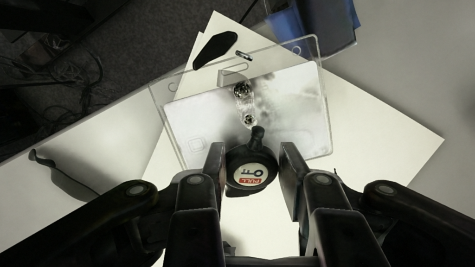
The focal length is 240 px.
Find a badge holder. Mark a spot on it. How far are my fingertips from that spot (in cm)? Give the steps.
Where the fingertips would meet: pixel (250, 159), depth ~ 12.7 cm
Badge holder: pixel (295, 108), depth ~ 13.1 cm
Ahead = object depth - fingertip depth = 13.1 - 12.7 = 0.4 cm
Right of the fingertips ~ 2.5 cm
Down from the fingertips ~ -2.8 cm
Distance = sqrt(ahead**2 + right**2 + down**2) = sqrt(0.4**2 + 2.5**2 + (-2.8)**2) = 3.8 cm
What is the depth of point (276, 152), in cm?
13.8
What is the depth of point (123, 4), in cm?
77.0
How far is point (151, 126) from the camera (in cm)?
19.2
